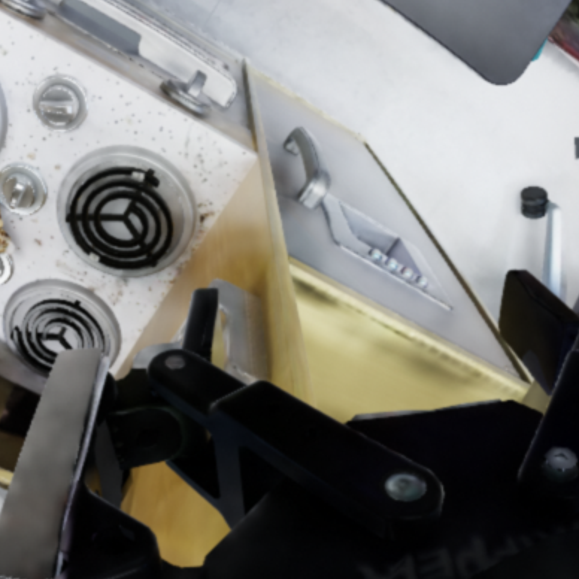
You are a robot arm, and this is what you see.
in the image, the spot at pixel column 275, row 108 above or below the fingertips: above
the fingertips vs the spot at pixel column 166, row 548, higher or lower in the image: higher
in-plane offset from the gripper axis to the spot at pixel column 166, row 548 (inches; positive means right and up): [-3.3, -6.8]
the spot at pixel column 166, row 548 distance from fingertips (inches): 7.7
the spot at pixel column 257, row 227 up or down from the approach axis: down
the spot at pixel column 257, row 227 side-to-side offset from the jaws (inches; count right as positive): -1.1
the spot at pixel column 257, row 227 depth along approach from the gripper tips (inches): 8.8
